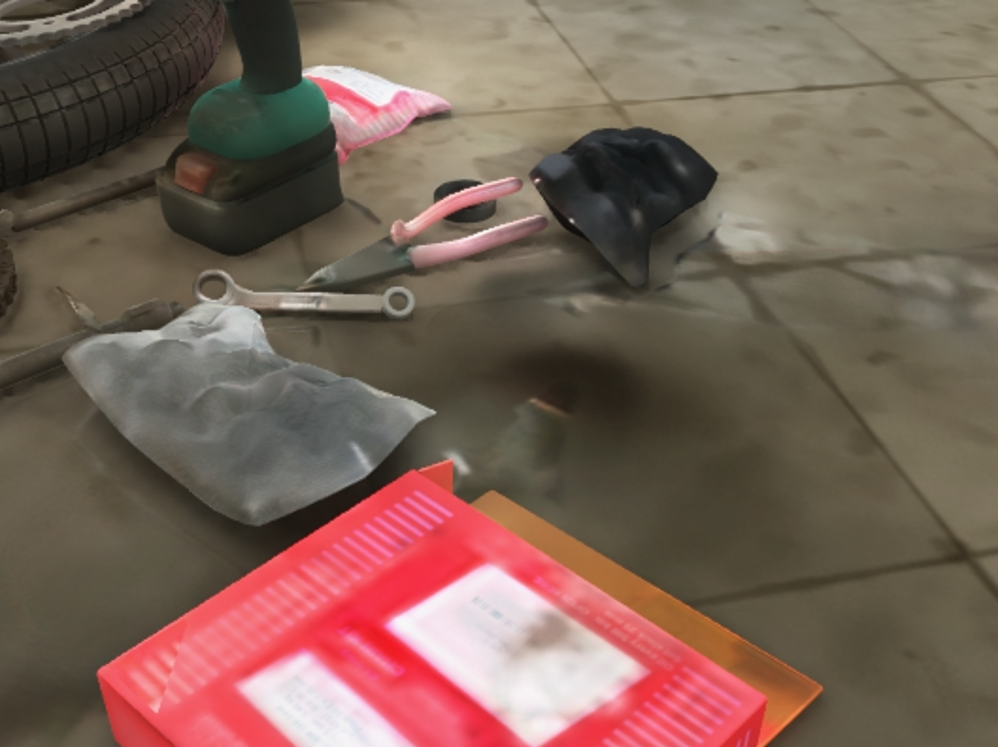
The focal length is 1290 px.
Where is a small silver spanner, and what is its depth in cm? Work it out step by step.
Position in the image: (361, 302)
Opposite edges: (192, 286), (414, 306)
Apparent size = sqrt((414 - 192)^2 + (306 - 286)^2) = 223 px
Physical size ≈ 13.7 cm
Depth = focal length * physical size / apparent size = 1290 * 13.7 / 223 = 79.3 cm
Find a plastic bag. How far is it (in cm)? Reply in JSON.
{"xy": [231, 432], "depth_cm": 65.0}
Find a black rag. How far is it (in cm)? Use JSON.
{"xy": [615, 187], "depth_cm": 88.0}
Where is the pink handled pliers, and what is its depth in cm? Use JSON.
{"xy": [376, 255], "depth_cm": 83.9}
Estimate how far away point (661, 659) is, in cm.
52.0
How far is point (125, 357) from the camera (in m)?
0.697
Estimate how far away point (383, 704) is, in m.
0.498
